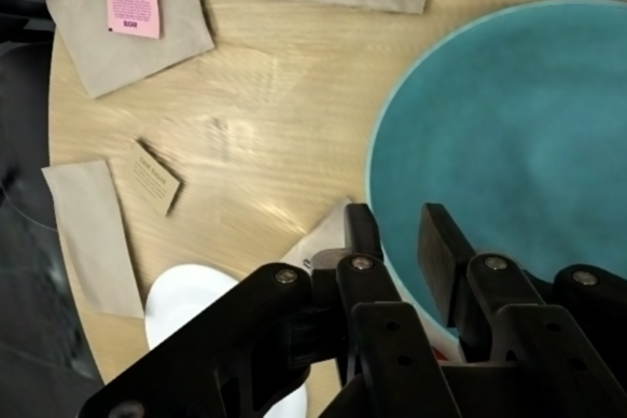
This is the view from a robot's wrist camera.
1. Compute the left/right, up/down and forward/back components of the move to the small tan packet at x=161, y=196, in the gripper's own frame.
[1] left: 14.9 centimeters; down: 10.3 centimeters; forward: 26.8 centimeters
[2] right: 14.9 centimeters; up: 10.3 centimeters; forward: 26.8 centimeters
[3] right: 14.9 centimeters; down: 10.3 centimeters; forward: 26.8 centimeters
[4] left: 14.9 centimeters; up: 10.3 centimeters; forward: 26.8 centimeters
[1]
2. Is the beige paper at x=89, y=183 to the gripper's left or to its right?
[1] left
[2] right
[1]
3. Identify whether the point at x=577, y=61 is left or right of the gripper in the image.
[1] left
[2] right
[2]
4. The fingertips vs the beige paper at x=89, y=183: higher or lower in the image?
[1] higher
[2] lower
[2]
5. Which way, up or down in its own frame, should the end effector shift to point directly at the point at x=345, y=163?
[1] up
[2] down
[2]
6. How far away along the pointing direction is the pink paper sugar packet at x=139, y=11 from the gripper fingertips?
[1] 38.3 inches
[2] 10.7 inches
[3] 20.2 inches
[2]
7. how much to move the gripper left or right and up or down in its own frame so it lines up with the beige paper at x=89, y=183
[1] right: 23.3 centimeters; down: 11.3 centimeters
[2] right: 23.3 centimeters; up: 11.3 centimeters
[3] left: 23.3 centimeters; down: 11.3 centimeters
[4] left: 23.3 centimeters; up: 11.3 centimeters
[3]
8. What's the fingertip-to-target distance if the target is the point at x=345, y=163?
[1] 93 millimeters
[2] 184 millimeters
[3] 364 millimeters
[2]
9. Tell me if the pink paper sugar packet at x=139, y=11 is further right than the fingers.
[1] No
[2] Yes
[1]
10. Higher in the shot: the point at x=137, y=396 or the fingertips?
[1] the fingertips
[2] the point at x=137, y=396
[1]
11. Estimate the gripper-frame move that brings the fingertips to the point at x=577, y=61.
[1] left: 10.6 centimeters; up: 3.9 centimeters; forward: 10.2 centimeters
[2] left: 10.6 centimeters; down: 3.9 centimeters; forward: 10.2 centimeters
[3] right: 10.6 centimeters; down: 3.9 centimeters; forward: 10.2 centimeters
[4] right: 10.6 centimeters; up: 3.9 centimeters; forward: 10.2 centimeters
[4]
